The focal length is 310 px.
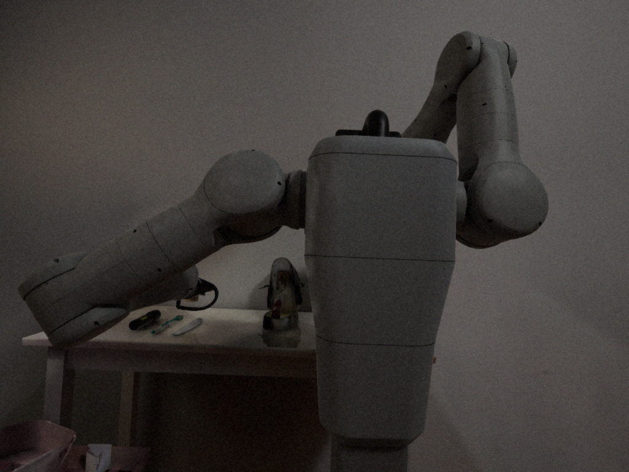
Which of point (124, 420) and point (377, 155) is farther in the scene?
point (124, 420)

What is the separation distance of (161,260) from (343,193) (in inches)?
10.37

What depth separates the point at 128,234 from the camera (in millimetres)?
428

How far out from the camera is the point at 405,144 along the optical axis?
41.2cm

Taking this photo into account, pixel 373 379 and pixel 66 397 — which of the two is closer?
pixel 373 379

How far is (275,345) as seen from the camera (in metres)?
0.746

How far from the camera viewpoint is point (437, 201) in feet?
1.326

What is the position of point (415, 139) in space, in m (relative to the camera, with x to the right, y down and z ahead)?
(0.135, -0.129, 0.416)

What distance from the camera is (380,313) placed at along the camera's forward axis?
0.402 metres

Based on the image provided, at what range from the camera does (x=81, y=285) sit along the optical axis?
0.400 m

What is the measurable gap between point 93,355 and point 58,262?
48.6 cm

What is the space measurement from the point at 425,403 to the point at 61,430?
79.8 centimetres

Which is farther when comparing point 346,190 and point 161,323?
point 161,323

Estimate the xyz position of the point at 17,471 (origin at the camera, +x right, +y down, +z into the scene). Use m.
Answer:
(-0.544, 0.430, 0.569)

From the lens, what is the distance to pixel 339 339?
1.329 feet

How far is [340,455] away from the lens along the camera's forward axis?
0.424 m

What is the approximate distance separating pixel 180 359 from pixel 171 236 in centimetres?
47.8
